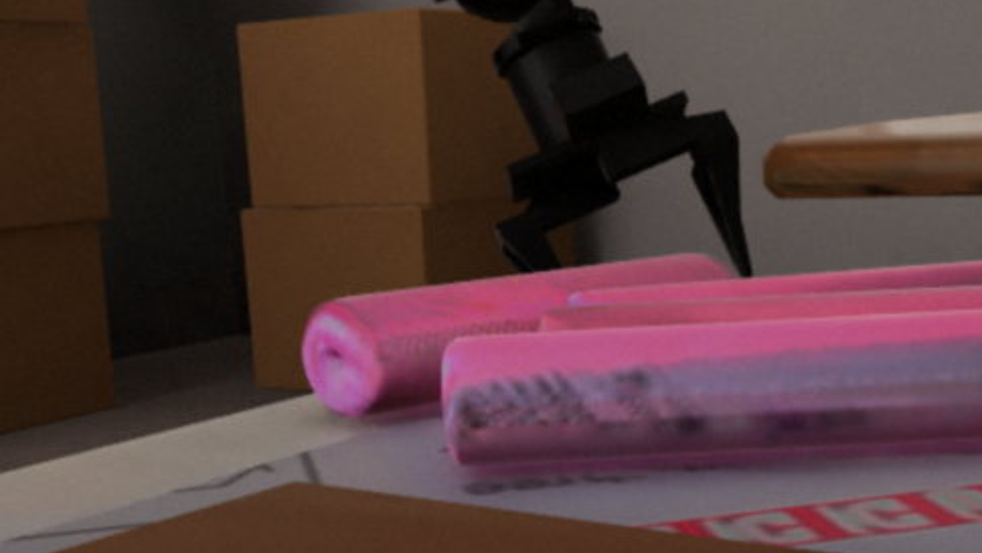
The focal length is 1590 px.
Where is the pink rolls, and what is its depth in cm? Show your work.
Pixel: (553, 404)
Edges: (761, 320), (768, 451)
Size in the image = sqrt((768 - 761)^2 + (451 - 320)^2) = 131 px
Physical size: about 2.5 cm
Distance from the camera = focal length * physical size / size in the image = 1590 * 2.5 / 131 = 30.3 cm
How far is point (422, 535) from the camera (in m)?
0.243
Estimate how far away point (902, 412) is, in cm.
29.8
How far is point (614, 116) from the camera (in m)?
0.773
